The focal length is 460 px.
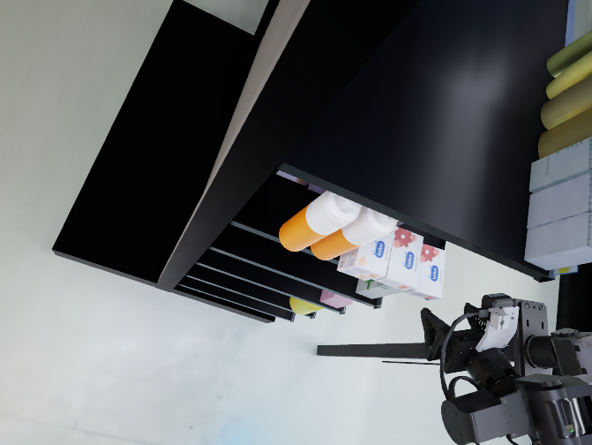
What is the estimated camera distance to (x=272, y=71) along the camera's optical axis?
0.396 m

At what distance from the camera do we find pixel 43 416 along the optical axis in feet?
5.159

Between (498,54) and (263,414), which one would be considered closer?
(498,54)

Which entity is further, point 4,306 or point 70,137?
point 70,137

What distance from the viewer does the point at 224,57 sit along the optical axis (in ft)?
6.657

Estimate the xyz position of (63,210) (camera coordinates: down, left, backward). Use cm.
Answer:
(-4.5, 87.2, -175.4)

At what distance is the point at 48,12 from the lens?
1.922m

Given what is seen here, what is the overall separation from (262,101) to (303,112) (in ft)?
0.135

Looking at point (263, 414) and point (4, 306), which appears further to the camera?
point (263, 414)

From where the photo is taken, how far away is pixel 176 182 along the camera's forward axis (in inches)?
71.54

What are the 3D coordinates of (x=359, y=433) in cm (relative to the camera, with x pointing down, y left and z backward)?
(88.6, -26.7, -192.7)

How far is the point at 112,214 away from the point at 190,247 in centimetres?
78.5

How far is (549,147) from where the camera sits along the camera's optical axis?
680 millimetres

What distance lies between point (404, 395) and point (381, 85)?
68.78 inches

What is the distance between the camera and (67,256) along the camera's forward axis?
65.52 inches

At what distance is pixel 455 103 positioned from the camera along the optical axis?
0.666 meters

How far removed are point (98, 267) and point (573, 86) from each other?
5.236 feet
